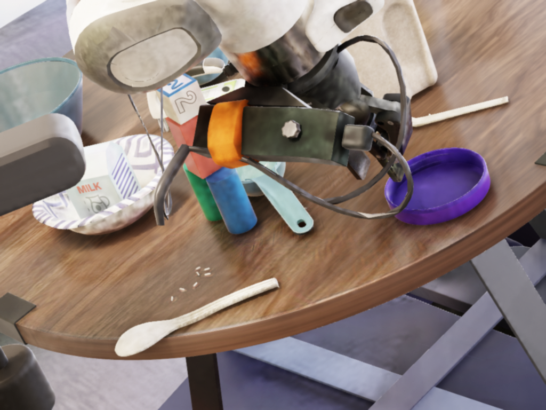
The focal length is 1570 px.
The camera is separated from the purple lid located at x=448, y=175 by 1.40 m.
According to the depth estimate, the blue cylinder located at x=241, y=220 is 1.44 m from the camera.
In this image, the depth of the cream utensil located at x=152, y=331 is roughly 1.35 m.
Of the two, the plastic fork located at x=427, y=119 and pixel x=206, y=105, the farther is the plastic fork located at x=427, y=119.
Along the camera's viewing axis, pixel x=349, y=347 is 1.98 m out.
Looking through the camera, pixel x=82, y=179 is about 1.52 m away.
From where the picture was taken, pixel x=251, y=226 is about 1.45 m away.
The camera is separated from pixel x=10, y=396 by 0.81 m.
